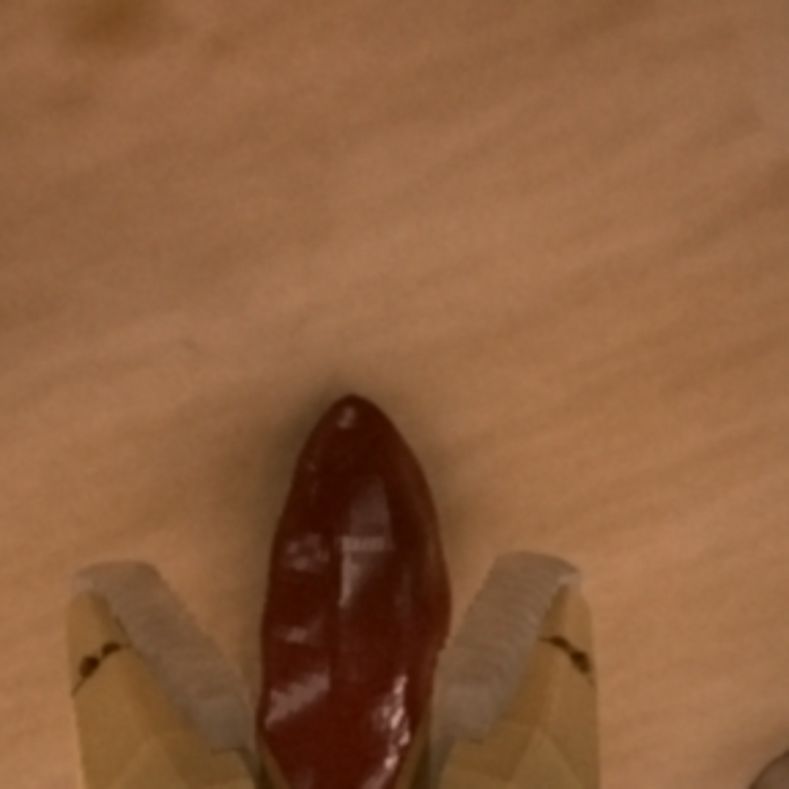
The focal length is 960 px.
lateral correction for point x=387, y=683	Right.
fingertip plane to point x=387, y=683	2.0 centimeters.
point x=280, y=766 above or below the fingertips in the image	Below.
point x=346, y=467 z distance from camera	23.0 centimeters.
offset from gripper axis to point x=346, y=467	Right 0.6 centimeters, up 1.5 centimeters.
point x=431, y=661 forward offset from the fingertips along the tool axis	2.9 centimeters.
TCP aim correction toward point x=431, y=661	Right 2.9 centimeters, down 3.9 centimeters.
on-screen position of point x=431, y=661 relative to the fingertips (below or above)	Below.
